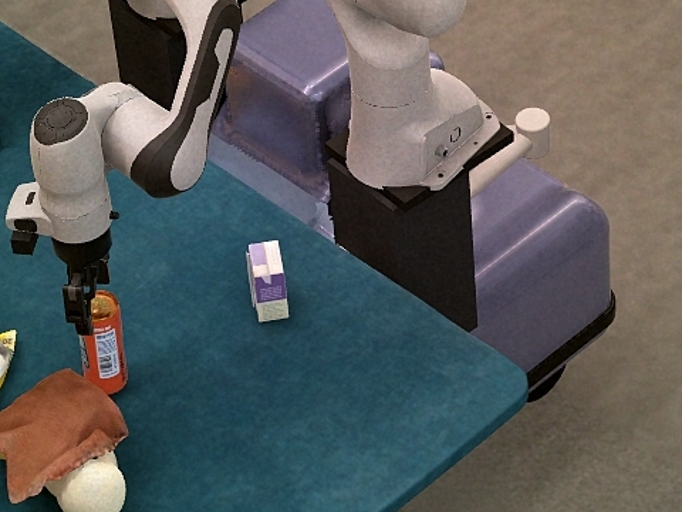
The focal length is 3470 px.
The camera sees the reddish brown cloth at (36, 440) at a depth of 4.40 m.
The depth of the purple carton at (262, 263) is 4.60 m.
Of the point at (554, 326) and the point at (233, 16), the more distant from the viewpoint is the point at (554, 326).
